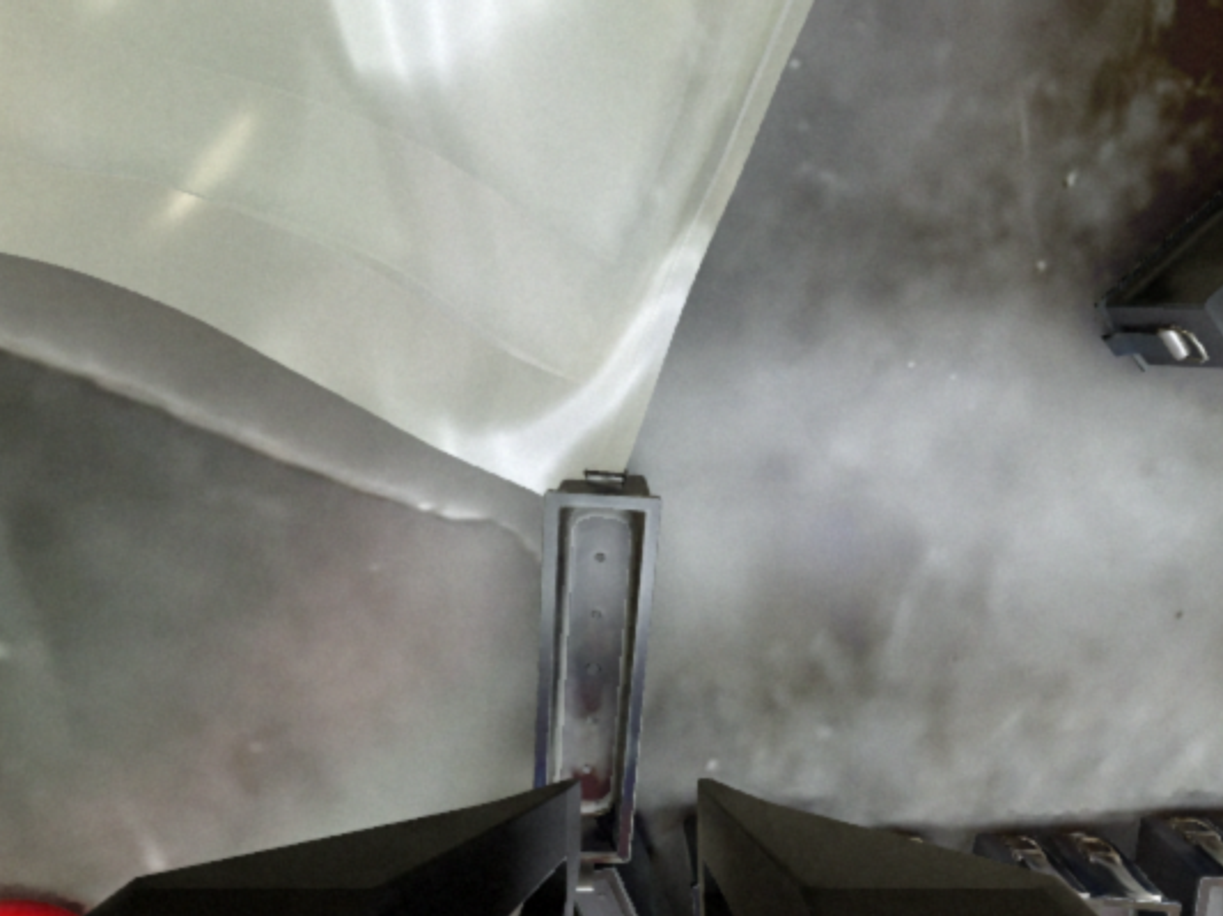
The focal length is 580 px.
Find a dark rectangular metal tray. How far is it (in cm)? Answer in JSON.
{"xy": [609, 641], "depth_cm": 18.5}
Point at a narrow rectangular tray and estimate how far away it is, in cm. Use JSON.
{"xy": [1182, 295], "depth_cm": 16.6}
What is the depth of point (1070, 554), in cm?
21.6
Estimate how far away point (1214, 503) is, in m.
0.214
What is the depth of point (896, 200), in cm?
17.9
